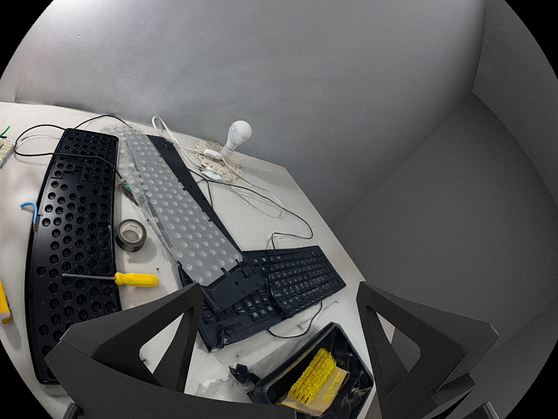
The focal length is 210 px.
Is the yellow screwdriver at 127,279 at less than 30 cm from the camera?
yes
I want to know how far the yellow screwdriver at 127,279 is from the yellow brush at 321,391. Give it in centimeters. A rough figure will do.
Roughly 34 cm in a straight line.
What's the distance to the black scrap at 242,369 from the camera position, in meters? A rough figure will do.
About 0.24 m from the camera.
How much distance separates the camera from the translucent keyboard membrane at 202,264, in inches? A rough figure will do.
About 12 in from the camera.
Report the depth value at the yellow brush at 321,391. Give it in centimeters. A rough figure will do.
I'd say 25 cm.
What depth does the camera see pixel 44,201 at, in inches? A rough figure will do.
Around 7 in.
